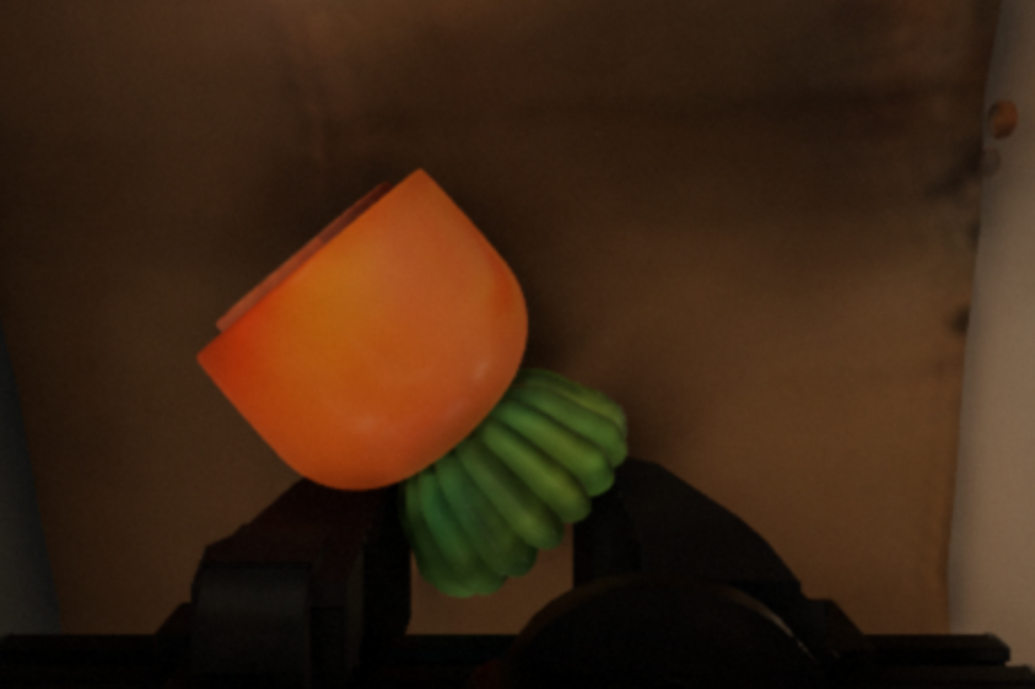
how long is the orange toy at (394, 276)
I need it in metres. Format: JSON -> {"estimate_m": 0.043}
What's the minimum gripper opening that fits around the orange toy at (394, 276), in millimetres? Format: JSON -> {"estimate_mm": 30}
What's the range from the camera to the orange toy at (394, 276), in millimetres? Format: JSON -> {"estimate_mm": 91}
